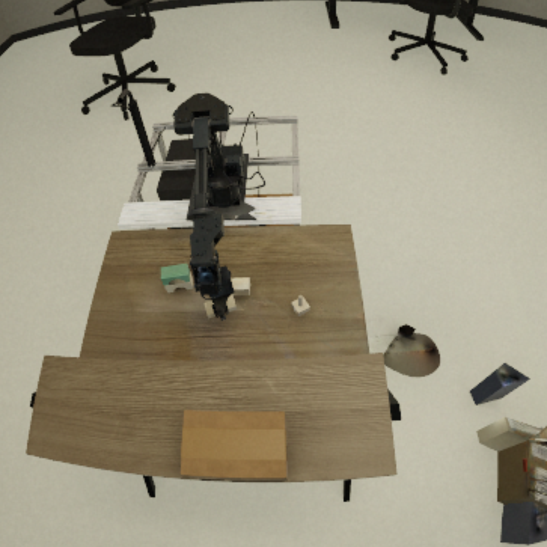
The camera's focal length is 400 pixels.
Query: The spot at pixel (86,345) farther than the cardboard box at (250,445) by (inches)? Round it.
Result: Roughly 12 inches.
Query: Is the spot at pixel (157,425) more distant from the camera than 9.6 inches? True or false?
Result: True.
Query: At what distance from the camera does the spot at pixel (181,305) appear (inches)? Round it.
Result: Roughly 35 inches.
